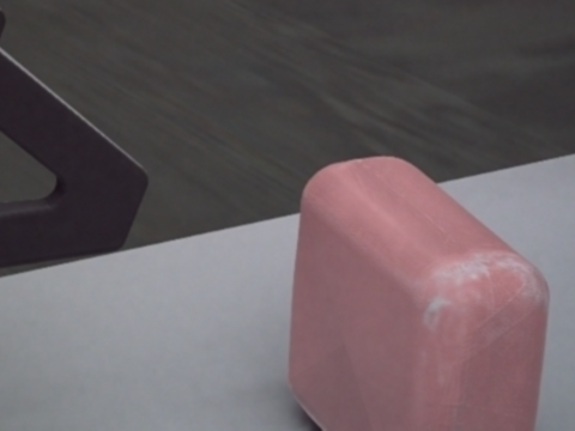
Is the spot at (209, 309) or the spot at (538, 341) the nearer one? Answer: spot at (538, 341)
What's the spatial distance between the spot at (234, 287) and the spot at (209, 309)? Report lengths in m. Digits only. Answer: 0.015
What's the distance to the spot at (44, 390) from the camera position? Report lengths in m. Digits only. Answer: 0.655
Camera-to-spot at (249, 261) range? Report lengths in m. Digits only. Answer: 0.728
